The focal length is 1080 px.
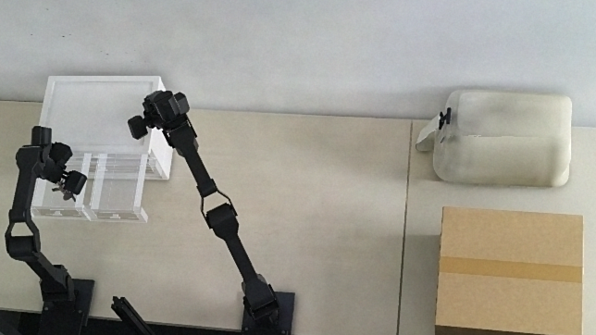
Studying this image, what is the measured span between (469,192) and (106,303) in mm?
1096

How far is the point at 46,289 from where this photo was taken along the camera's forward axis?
9.889 feet

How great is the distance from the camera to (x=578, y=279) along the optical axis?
109.43 inches

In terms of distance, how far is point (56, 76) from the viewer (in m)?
3.20

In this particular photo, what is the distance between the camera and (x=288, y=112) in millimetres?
3316

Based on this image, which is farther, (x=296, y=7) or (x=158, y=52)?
(x=158, y=52)

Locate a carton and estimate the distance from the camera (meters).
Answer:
(524, 255), 2.823 meters

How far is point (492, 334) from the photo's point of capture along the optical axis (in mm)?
2782

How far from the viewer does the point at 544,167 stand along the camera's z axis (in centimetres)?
298.8

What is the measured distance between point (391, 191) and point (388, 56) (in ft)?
1.40

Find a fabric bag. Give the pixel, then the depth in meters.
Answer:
(516, 155), 2.961 meters

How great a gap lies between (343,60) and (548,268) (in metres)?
0.78

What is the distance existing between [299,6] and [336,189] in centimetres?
64.0

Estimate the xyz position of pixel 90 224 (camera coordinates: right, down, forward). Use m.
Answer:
(-0.628, 0.173, 3.239)

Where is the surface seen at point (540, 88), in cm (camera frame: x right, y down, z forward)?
(66.5, -21.7, 300.9)

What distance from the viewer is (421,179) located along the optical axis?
10.402 feet

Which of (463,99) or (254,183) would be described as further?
(254,183)

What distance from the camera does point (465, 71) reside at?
2.97 meters
